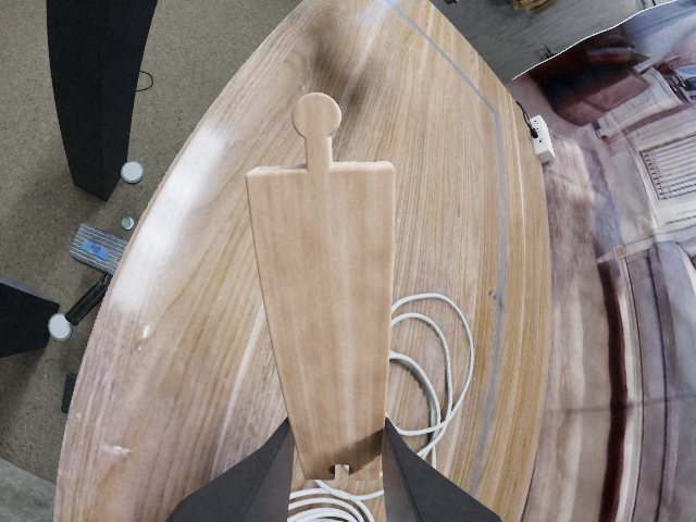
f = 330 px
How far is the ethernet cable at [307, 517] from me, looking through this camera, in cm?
Approximately 20.7 cm
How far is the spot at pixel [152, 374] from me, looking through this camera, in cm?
Approximately 18.3 cm
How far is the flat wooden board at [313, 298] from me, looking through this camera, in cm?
Approximately 9.5 cm
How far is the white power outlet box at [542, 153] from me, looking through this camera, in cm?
Approximately 77.5 cm
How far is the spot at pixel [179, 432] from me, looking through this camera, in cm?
Approximately 18.4 cm
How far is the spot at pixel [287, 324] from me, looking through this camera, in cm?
Approximately 9.9 cm
